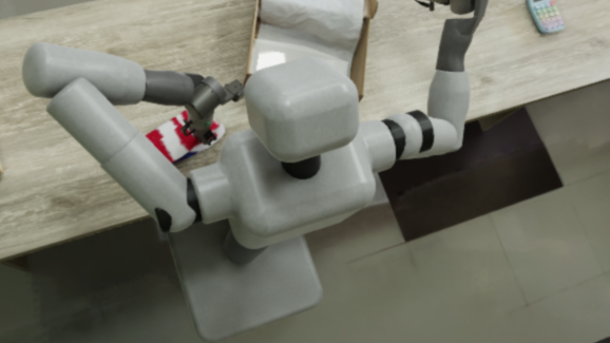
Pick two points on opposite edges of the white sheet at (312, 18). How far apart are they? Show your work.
Physical size ≈ 27.5 cm
Opposite edges: (260, 8), (360, 29)
Apparent size = √((360 − 260)² + (29 − 8)²) = 102 px
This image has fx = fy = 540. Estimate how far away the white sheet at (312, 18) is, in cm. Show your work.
Depth = focal length × physical size / apparent size = 540 × 27.5 / 102 = 145.6 cm
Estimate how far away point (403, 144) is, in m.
1.012
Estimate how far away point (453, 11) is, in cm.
122.2
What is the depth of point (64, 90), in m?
0.842
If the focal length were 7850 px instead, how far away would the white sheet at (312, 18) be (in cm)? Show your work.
Depth = focal length × physical size / apparent size = 7850 × 27.5 / 102 = 2116.4 cm
